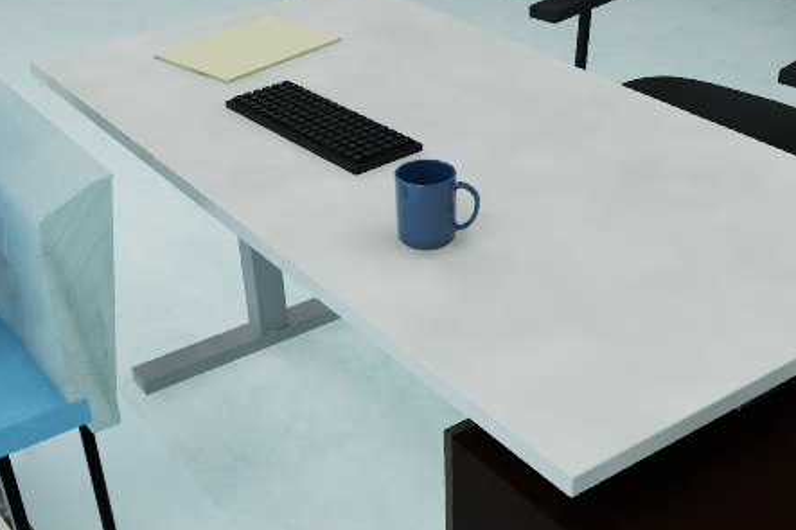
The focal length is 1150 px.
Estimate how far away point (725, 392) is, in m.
1.22
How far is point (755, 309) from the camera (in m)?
1.35
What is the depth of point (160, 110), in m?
1.91
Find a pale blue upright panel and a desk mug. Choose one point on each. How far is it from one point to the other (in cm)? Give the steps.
Pale blue upright panel: pixel (24, 175), depth: about 160.6 cm
Desk mug: pixel (419, 196), depth: about 144.6 cm
Gap in the image plane: about 55.6 cm
Depth gap = 160.6 - 144.6 = 16.0 cm
Total distance = sqrt(gap in the image plane^2 + depth gap^2) = sqrt(55.6^2 + 16.0^2) = 57.9 cm
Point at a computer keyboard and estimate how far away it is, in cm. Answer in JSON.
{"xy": [275, 110], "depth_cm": 184.9}
